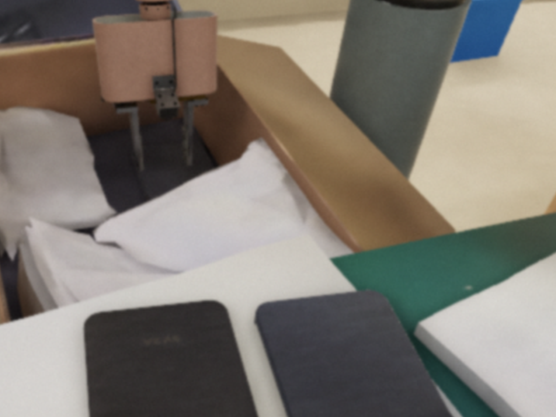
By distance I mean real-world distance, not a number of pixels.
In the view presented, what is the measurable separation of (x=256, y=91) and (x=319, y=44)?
1.872 metres

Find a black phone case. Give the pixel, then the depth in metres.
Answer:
(186, 393), 0.446 metres

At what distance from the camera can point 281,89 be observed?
96.5 centimetres

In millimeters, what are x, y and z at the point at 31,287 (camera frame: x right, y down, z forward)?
(-252, 80, 598)

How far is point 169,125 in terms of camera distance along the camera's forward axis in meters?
1.094

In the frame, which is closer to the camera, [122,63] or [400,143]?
[122,63]

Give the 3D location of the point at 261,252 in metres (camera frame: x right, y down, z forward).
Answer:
(-0.017, 0.043, 0.595)

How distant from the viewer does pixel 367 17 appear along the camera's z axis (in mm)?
949

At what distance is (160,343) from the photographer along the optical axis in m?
0.478

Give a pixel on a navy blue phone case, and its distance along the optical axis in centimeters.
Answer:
(381,389), 47.6 centimeters

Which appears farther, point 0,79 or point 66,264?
point 0,79

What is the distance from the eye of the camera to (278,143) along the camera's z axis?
2.612 feet

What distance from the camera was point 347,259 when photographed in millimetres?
607

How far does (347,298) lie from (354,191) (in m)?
0.249

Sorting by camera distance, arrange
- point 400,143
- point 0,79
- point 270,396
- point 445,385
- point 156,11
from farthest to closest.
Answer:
point 400,143
point 0,79
point 156,11
point 445,385
point 270,396

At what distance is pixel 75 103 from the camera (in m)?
0.989

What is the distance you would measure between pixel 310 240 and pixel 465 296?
0.501 feet

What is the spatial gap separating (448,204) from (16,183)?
55.57 inches

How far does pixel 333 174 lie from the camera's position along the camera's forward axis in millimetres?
786
